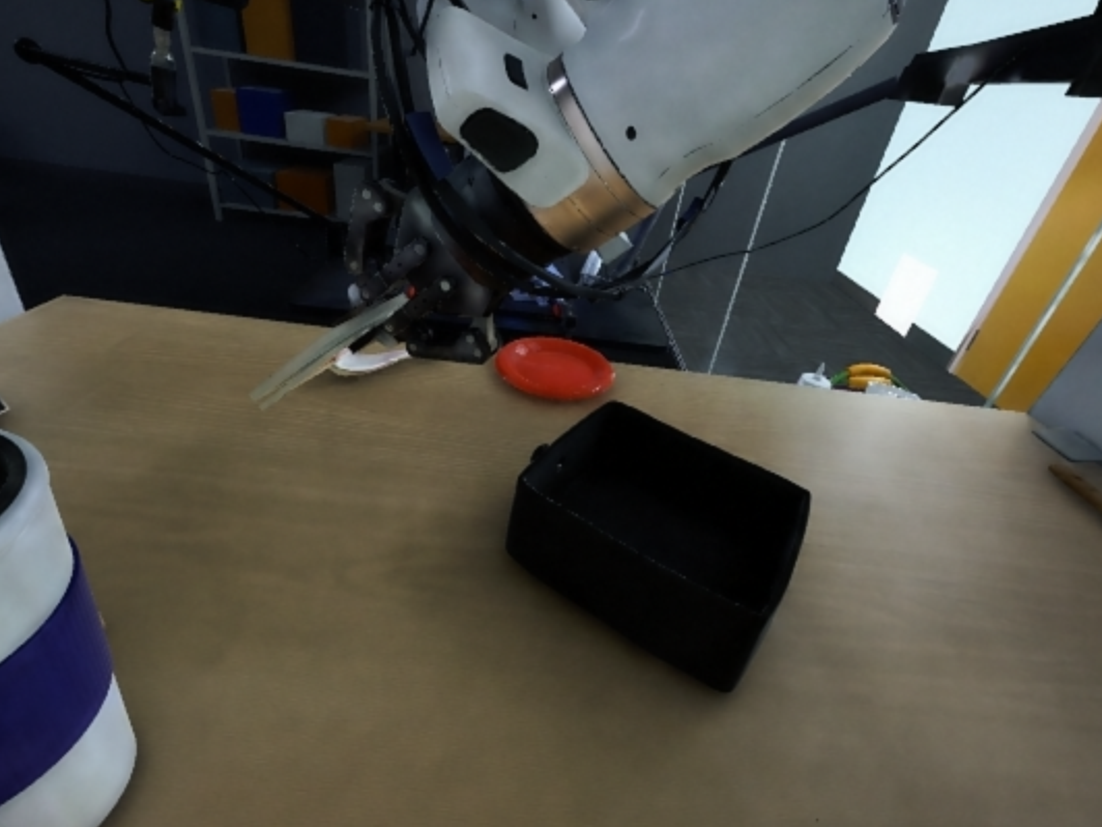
- the black box at pixel column 703, row 525 observed depth: 412 millimetres
- the black box at pixel column 703, row 525 width, estimated: 168 millimetres
